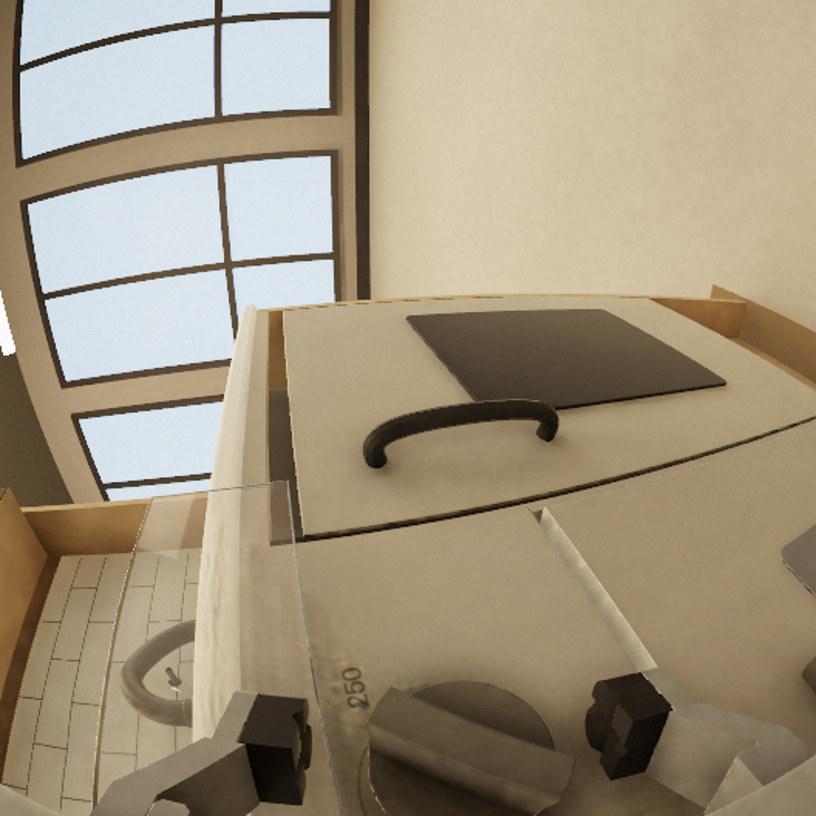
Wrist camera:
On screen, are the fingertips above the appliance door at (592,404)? nope
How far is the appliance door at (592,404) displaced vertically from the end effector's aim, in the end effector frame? up by 0.060 meters
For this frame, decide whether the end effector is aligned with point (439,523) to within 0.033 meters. yep
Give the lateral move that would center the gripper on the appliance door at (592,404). right by 0.099 meters
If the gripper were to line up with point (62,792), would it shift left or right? left
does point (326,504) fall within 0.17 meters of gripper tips yep
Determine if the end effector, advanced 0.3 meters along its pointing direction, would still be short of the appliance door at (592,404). nope
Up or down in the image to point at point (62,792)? down
